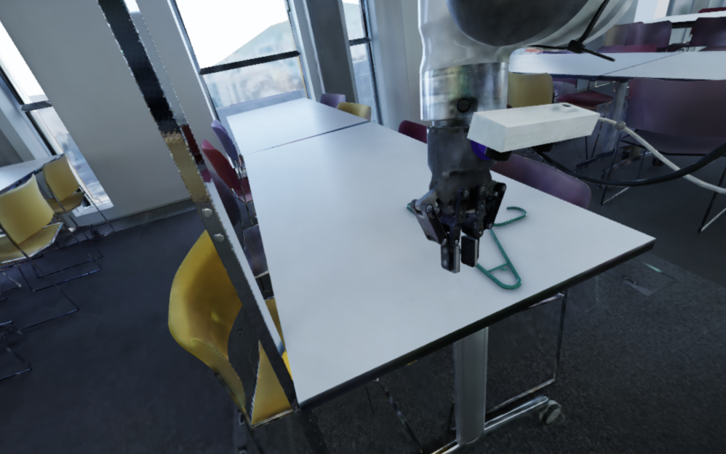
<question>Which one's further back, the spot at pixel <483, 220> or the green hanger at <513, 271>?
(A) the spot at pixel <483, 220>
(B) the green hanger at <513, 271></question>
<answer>(B) the green hanger at <513, 271></answer>
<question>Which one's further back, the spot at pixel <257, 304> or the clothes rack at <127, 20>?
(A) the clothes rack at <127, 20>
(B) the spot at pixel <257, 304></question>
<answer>(B) the spot at pixel <257, 304></answer>
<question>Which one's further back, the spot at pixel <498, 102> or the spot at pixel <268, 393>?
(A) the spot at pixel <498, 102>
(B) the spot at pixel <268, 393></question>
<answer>(B) the spot at pixel <268, 393></answer>
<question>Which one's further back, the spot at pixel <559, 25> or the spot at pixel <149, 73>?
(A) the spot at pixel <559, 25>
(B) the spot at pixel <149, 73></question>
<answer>(B) the spot at pixel <149, 73></answer>
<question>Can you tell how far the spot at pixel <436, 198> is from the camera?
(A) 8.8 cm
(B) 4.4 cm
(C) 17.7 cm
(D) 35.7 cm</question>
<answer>(D) 35.7 cm</answer>
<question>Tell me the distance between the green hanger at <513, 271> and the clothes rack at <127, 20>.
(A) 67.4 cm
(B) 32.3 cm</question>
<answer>(A) 67.4 cm</answer>
